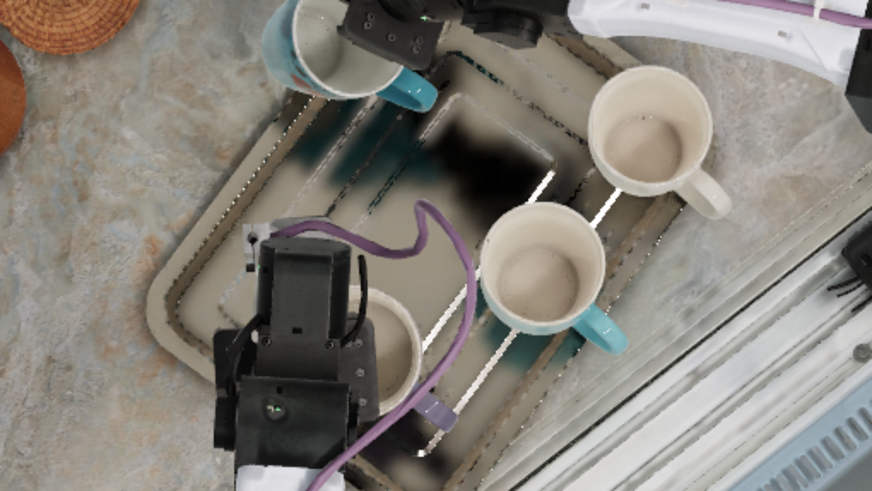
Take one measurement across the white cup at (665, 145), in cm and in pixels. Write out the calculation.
Real size ≈ 8.0 cm
Opposite edges: (595, 162), (712, 134)
Apparent size = √((712 − 595)² + (162 − 134)²) = 120 px
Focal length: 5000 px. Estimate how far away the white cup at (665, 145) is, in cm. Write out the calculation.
Depth = focal length × real size ÷ apparent size = 5000 × 8.0 ÷ 120 = 333.3 cm
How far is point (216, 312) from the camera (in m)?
3.38
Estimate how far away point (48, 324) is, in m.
3.38
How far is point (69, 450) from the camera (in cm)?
336.7
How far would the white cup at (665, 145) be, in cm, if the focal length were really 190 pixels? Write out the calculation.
Depth = focal length × real size ÷ apparent size = 190 × 8.0 ÷ 120 = 12.7 cm
